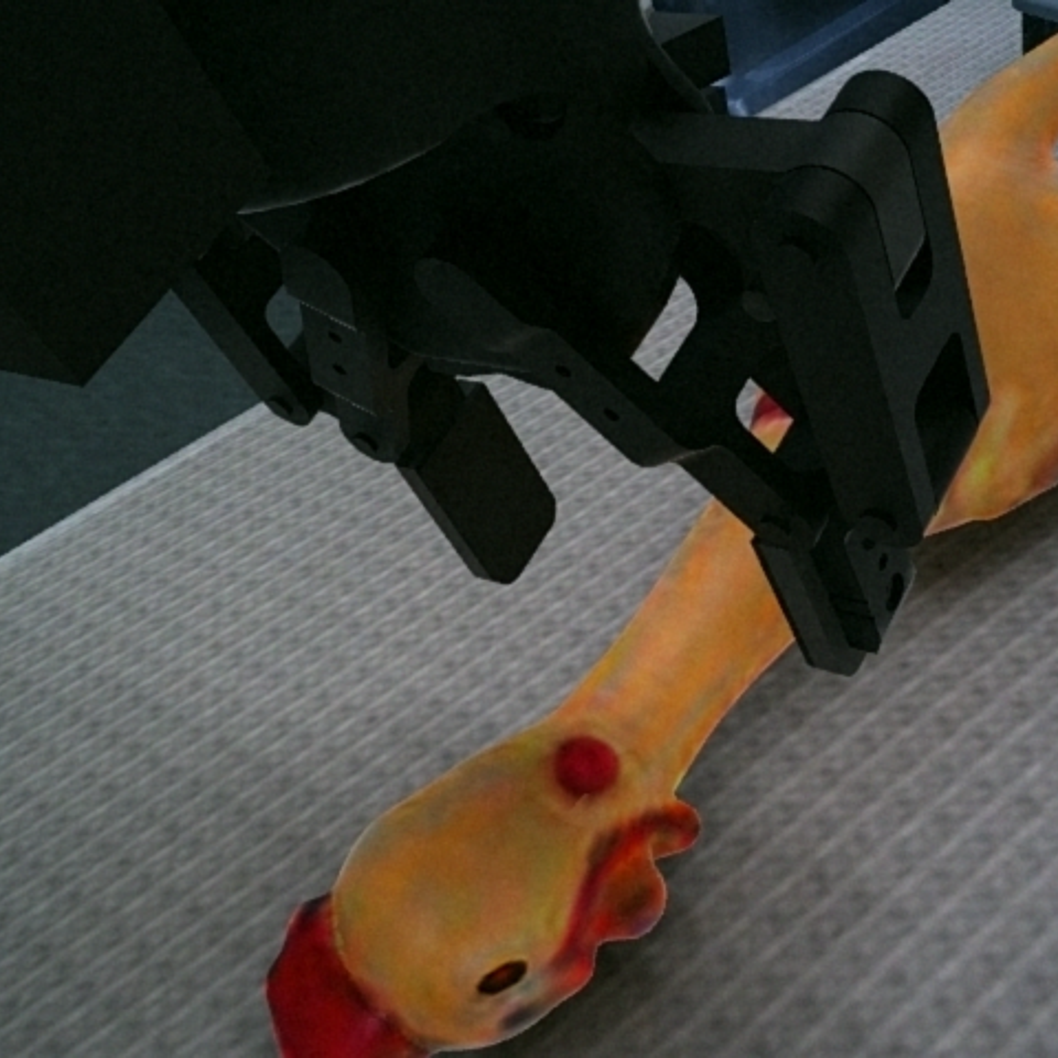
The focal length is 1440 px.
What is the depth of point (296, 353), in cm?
26.2
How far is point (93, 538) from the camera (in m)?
0.423
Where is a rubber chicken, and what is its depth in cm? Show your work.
Location: (466, 884)
Edges: (478, 752), (648, 932)
Apparent size = √((648 - 478)² + (932 - 752)²) = 248 px
Actual size ≈ 4.1 cm
Distance = focal length × actual size / apparent size = 1440 × 4.1 / 248 = 23.8 cm
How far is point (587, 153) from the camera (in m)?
0.168
